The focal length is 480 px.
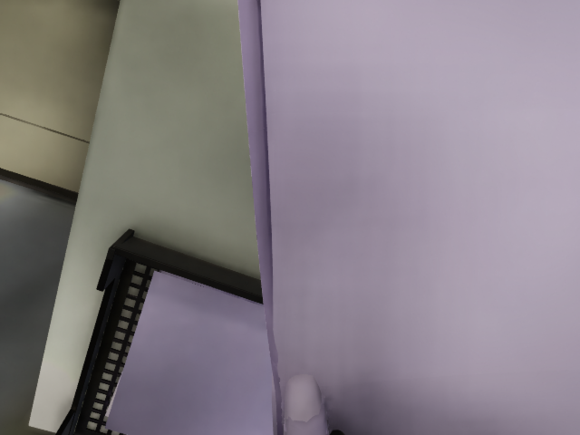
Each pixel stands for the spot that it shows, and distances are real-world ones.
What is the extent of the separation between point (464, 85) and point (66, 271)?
489mm

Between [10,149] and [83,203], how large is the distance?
90.6 cm

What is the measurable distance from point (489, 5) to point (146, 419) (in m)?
0.566

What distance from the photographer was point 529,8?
0.083m

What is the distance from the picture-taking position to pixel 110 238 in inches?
18.93

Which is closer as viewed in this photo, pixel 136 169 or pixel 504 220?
pixel 504 220

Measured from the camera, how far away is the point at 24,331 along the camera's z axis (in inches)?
28.20

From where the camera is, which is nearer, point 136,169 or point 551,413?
point 551,413

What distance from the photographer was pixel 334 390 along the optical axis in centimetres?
9.6

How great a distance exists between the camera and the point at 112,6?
110.6 cm

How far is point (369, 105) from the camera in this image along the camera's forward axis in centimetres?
8.6

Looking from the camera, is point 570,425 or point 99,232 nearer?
point 570,425

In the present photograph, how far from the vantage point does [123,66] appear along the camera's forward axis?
1.411 ft

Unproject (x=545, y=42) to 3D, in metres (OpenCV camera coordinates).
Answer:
(0.045, -0.031, 0.085)

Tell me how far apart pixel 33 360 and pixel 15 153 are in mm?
732

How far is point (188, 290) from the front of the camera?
0.492 metres

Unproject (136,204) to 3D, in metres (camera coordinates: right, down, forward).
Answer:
(-0.152, -0.013, 0.470)
